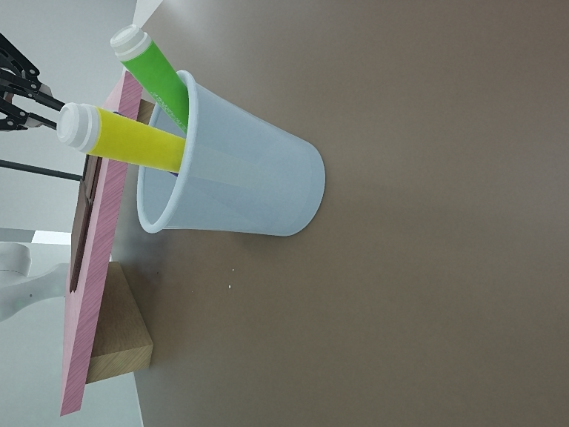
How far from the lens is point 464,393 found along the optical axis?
0.340 feet

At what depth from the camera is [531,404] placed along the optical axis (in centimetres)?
8.9

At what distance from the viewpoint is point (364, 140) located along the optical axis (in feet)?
0.517

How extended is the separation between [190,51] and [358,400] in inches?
22.66

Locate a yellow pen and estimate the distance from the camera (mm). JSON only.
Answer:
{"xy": [87, 127], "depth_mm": 80}

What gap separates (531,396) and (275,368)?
151 mm

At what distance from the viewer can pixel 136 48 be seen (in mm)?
100

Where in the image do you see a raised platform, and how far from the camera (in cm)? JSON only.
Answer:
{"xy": [117, 320], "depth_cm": 44.0}

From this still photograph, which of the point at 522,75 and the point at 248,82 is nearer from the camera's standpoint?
the point at 522,75

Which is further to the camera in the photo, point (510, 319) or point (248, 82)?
point (248, 82)

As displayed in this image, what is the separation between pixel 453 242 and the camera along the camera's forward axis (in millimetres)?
114

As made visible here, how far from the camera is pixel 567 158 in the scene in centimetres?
9.0

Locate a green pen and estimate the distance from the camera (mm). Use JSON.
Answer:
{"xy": [175, 101], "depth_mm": 121}

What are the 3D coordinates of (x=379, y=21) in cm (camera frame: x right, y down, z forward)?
(6.4, -12.9, 16.1)

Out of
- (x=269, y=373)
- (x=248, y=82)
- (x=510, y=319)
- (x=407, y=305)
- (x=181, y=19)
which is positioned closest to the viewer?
(x=510, y=319)

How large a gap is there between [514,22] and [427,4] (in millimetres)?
51

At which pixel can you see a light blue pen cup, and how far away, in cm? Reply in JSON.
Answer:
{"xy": [267, 192], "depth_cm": 14.5}

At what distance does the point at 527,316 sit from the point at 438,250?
0.039 m

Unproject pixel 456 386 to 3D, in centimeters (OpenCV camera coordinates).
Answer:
(7.7, 7.7, 10.6)

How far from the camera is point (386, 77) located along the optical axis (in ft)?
0.498

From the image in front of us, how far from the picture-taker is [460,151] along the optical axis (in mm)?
117
